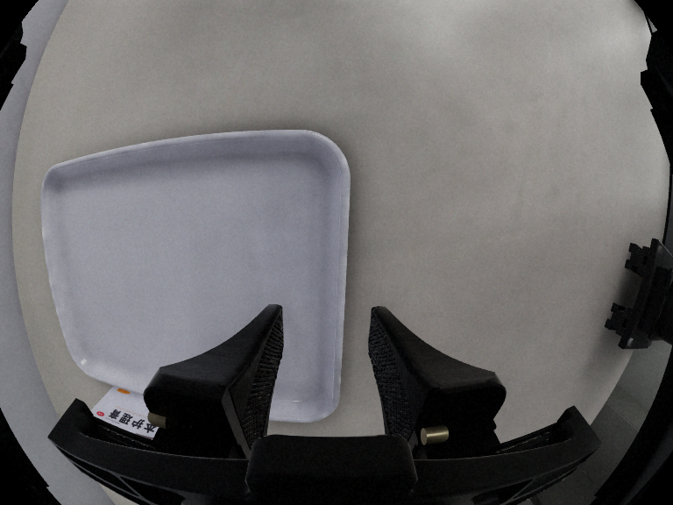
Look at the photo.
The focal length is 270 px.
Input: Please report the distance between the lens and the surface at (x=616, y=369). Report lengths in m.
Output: 0.215 metres
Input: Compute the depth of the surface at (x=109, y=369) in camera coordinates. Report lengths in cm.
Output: 16.8 centimetres
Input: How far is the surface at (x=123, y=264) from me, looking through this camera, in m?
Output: 0.154 metres
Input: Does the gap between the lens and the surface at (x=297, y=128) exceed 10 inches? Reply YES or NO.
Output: NO
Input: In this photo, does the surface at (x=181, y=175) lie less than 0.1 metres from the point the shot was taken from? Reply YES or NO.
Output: NO
